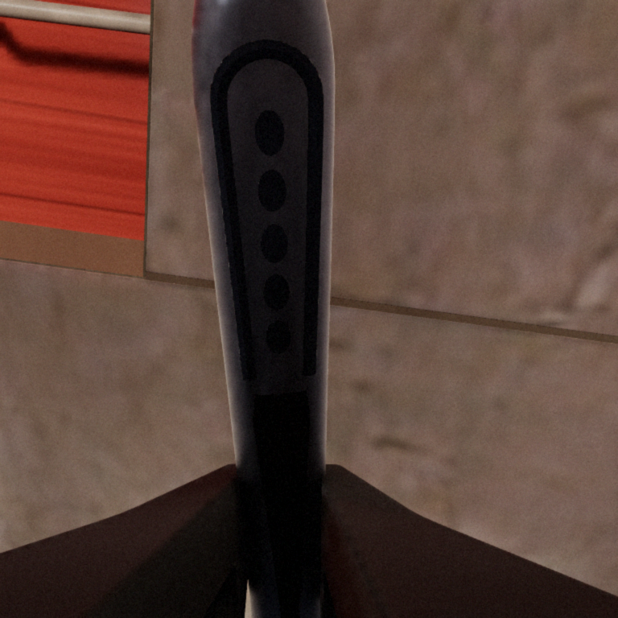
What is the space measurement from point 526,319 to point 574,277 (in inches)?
0.79

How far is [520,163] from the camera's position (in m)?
0.18

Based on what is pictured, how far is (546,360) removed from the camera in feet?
0.71

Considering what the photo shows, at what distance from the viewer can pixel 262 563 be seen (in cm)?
7.8

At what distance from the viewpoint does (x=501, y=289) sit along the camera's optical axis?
20.0 cm

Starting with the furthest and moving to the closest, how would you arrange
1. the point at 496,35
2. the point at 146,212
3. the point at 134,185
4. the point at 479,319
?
the point at 134,185
the point at 479,319
the point at 146,212
the point at 496,35

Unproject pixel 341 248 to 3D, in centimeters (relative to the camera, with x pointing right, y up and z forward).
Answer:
(1.0, 1.9, 19.2)

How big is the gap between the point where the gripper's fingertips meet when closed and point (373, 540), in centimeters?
4.6

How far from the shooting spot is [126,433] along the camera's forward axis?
0.23m

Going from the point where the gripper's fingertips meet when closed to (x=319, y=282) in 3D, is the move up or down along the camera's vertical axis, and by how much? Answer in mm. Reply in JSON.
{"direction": "up", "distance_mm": 30}

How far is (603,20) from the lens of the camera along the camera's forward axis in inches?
6.23

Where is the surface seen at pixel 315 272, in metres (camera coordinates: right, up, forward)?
(0.001, 0.003, 0.059)

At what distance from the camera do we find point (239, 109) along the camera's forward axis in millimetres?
51

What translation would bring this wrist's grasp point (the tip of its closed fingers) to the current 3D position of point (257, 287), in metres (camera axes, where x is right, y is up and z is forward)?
(-0.001, 0.030, -0.029)

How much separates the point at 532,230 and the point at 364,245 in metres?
0.05

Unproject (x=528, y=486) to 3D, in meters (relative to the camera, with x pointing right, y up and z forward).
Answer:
(0.087, -0.070, 0.248)

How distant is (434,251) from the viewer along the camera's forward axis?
192 mm

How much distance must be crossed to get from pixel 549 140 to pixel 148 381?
0.15m

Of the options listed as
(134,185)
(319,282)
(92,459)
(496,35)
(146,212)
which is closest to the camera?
(319,282)

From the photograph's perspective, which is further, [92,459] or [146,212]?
[92,459]

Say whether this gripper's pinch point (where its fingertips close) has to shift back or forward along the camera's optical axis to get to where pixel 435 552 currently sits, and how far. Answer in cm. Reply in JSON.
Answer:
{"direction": "back", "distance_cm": 4.7}

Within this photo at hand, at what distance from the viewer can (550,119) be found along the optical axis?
171 mm

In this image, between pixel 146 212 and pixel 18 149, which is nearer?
pixel 146 212

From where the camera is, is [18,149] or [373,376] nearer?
[373,376]

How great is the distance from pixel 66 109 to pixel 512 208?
2.365ft

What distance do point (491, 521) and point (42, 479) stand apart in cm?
18.1

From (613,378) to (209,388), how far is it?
142 millimetres
